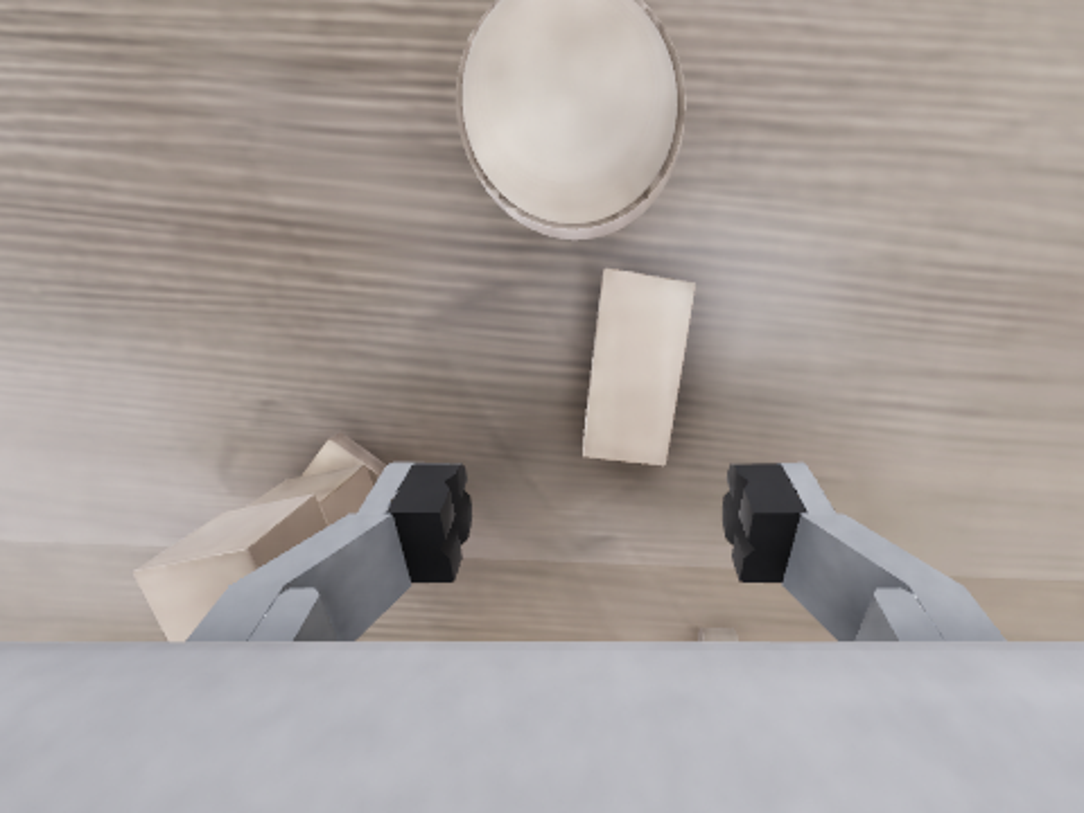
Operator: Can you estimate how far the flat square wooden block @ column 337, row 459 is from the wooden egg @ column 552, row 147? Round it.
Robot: 14 cm
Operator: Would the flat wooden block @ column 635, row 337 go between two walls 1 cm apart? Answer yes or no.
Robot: no
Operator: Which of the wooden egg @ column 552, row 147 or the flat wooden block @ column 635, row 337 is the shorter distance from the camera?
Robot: the wooden egg
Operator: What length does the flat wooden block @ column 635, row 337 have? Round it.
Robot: 6 cm
